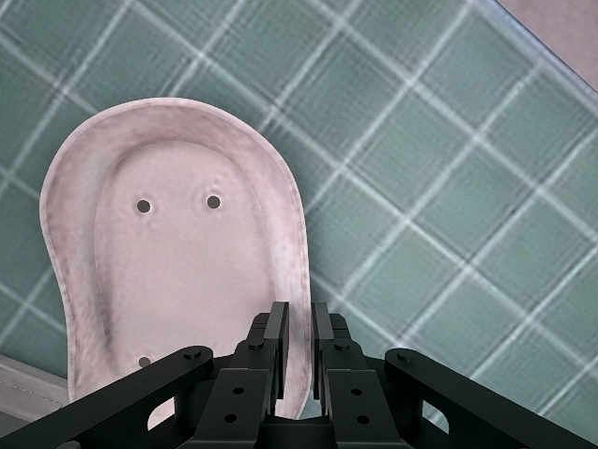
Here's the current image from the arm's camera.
Query: State how much farther from the camera the spot at pixel column 125, row 53 is than the spot at pixel column 473, row 412.
1) 4.4 centimeters 2) 7.3 centimeters 3) 12.0 centimeters 4) 19.6 centimeters
Result: 2) 7.3 centimeters
Query: Camera distance of the spot at pixel column 565, row 199?
1) 8.5 centimeters 2) 16.2 centimeters
Result: 2) 16.2 centimeters
Query: Tell me the distance from the viewpoint to the spot at pixel column 407, row 192.
1) 11.3 centimeters 2) 7.9 centimeters 3) 16.2 centimeters 4) 23.2 centimeters
Result: 3) 16.2 centimeters
